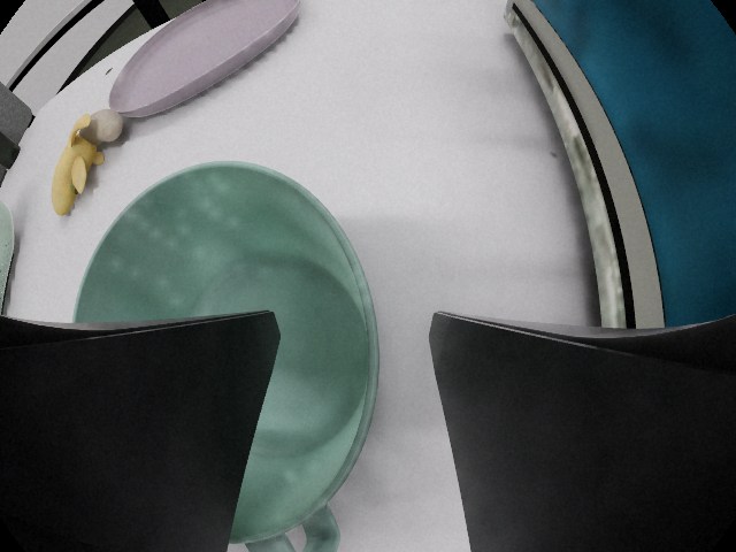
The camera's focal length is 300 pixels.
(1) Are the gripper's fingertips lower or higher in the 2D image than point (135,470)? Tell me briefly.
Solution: The gripper's fingertips are higher in the 2D image.
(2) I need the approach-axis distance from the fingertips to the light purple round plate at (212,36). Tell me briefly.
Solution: That'd be 32.2cm.
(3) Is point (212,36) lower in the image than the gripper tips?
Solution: No.
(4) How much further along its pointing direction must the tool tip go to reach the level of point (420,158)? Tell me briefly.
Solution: Point (420,158): 12.1cm.
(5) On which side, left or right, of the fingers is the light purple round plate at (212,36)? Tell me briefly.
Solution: Confirmed: left.
